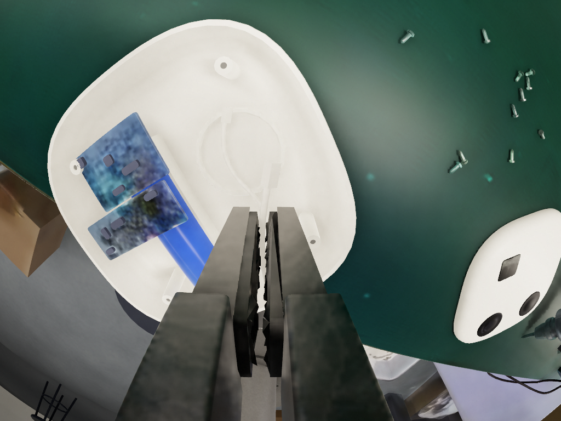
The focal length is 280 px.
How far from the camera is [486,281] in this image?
13.4 centimetres

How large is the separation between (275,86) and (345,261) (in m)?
0.088

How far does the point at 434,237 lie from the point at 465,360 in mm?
165

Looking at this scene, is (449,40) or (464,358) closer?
(449,40)

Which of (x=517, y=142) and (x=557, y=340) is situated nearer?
(x=517, y=142)

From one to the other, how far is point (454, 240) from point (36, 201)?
3.723 ft

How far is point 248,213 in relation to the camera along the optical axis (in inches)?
2.66

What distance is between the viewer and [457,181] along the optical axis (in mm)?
119

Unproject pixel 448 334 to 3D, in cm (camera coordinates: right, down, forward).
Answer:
(12.8, 9.4, 16.8)

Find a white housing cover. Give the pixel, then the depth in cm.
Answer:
(491, 303), 14.2 cm

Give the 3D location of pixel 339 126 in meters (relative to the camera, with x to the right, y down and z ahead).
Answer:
(0.024, -0.034, 0.108)

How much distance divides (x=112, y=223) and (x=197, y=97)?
60 mm

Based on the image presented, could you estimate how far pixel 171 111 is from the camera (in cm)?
10.0

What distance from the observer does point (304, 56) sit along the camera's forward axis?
9.6 cm

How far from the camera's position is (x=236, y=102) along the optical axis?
0.100m

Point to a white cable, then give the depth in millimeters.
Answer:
(224, 117), 98 millimeters

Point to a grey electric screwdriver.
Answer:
(548, 333)

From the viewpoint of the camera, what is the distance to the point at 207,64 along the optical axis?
0.093m

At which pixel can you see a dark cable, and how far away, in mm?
(503, 380), 312 mm

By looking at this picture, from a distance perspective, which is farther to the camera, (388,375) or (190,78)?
(388,375)

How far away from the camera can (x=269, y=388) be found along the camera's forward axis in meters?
0.727
